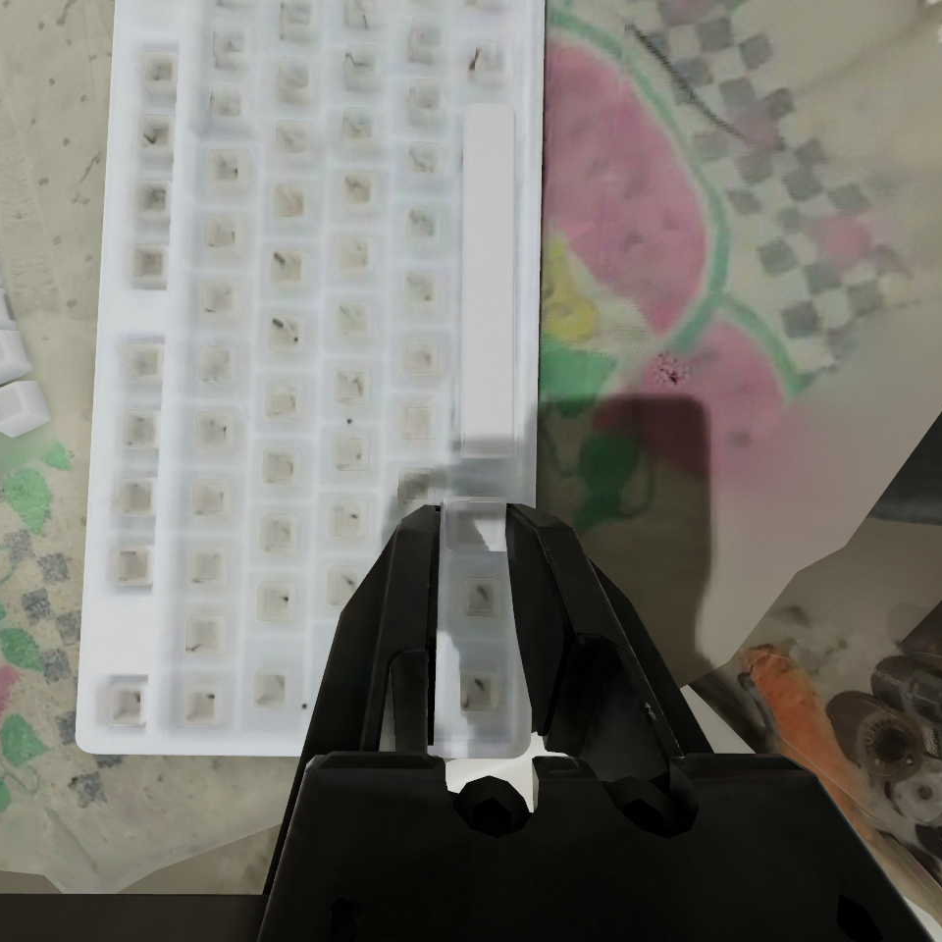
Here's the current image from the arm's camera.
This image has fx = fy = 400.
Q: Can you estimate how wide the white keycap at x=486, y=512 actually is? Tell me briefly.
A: roughly 0.6 inches
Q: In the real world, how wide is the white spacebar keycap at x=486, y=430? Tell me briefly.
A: 0.6 inches or so.
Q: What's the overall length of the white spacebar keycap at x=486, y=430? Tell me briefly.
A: Roughly 4.1 inches at its longest.
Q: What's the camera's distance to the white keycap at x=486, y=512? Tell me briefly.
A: 4.1 inches, roughly.
